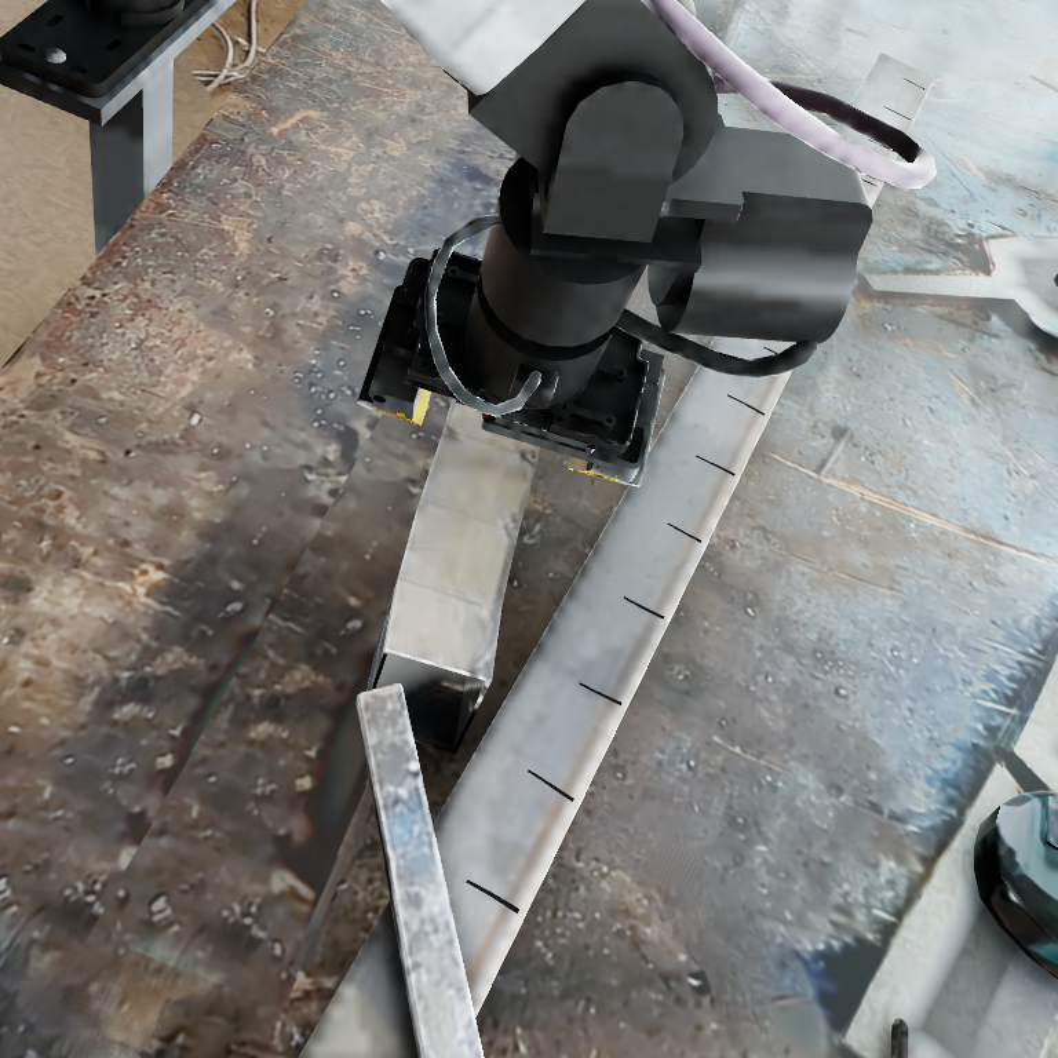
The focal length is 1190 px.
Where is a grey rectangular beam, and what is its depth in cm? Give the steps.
Position in the image: (595, 661)
Opposite edges: (537, 645), (633, 692)
Size in pixels = √((633 - 537)² + (692 - 645)²) = 107 px
Physical size ≈ 4.6 cm
Depth = focal length × physical size / size in pixels = 1190 × 4.6 / 107 = 51.2 cm
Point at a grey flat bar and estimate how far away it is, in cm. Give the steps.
Position in the image: (423, 977)
Opposite edges: (387, 881), (442, 869)
Size in pixels = √((442 - 387)² + (881 - 869)²) = 56 px
Physical size ≈ 2.1 cm
Depth = focal length × physical size / size in pixels = 1190 × 2.1 / 56 = 44.6 cm
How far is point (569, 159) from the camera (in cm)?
35.2
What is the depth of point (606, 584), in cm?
54.9
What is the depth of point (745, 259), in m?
0.41
